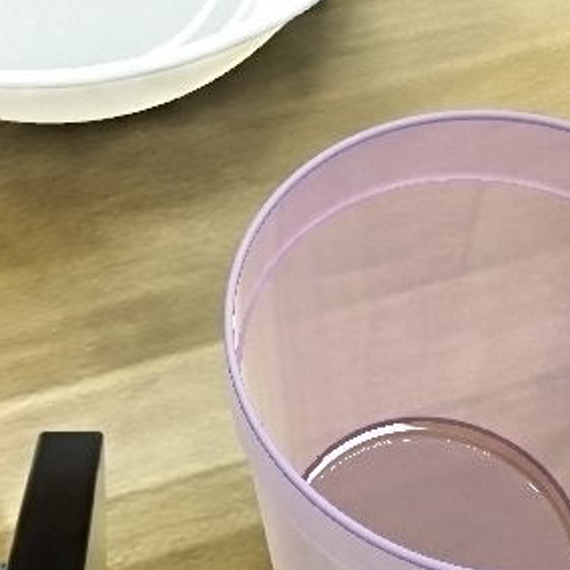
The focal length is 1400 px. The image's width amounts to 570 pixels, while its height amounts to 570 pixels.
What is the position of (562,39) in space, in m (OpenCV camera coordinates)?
(0.064, -0.057, 0.333)

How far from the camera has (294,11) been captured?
10.52 inches

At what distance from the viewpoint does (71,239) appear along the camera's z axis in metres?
0.29

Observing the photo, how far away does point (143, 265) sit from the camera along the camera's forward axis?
0.29m

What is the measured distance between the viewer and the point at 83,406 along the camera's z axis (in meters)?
0.27

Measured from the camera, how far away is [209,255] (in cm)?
29.4

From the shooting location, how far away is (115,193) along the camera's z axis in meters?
0.30

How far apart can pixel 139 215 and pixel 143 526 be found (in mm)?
73

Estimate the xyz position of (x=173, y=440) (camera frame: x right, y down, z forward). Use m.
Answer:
(-0.021, 0.030, 0.269)

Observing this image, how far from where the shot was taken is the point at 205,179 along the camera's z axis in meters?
0.31

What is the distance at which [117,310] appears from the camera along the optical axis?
0.29 metres
